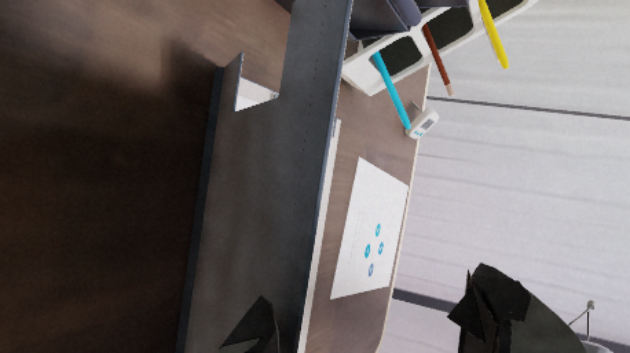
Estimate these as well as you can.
**Question:** Which side of the fingers is the light blue pencil at (380, 62) on, and how far over?
**Answer:** right: 31 millimeters

**Question:** Which side of the fingers is the yellow pen at (495, 43) on, and how far over?
**Answer:** right: 150 millimeters

**Question:** Which side of the fingers is the brown pencil at (435, 55) on, and how far over?
**Answer:** right: 95 millimeters

**Question:** Which side of the fingers is the surface at (194, 334) on, and how far over?
**Answer:** left: 115 millimeters

